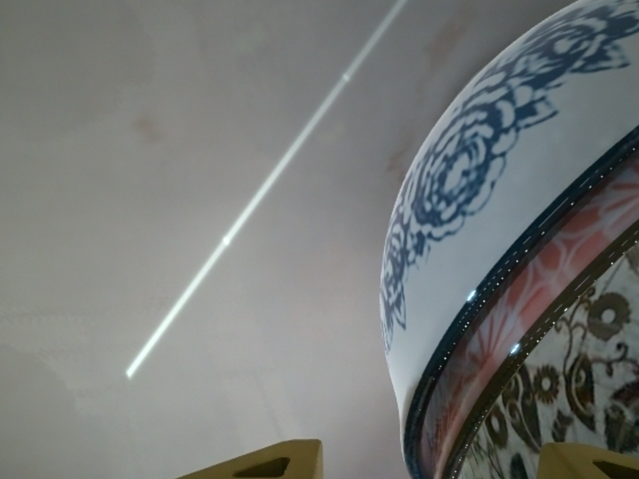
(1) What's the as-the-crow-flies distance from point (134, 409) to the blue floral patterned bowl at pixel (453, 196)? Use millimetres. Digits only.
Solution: 112
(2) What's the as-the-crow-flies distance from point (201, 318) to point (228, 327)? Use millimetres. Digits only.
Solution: 8
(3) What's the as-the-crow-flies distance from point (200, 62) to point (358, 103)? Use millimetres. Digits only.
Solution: 33
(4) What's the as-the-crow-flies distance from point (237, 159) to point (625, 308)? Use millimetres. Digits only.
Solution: 94
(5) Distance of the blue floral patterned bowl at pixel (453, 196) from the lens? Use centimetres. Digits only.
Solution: 9.2
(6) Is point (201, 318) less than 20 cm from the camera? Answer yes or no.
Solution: yes
